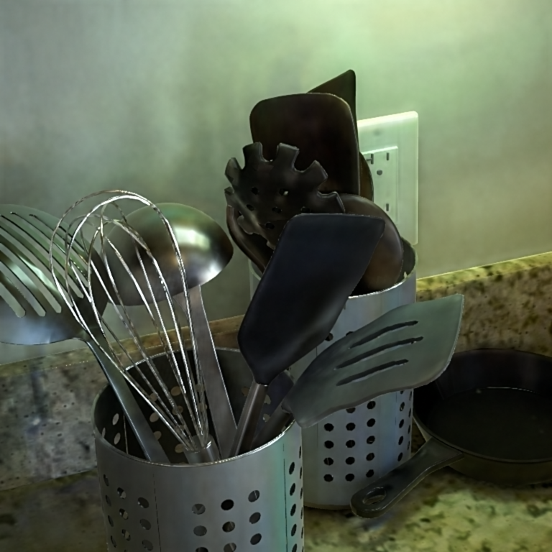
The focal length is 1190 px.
d(point [502, 34], the wire whisk at [195, 450]): 40.8 centimetres.
sensor-to-dark utensil at [286, 302] distance: 65.8 centimetres.
point [502, 34]-the wire whisk at [195, 450] closer to camera: The wire whisk at [195, 450].
the pasta fork at [266, 191] range from camera: 72.0 centimetres.
est. distance point [103, 290] to the slotted spoon at [16, 326]: 7.3 centimetres.
farther from viewpoint the slotted spatula at [435, 334] vs point [309, 545]: Point [309, 545].
closest to lens, point [373, 540] or the slotted spoon at [16, 326]: The slotted spoon at [16, 326].
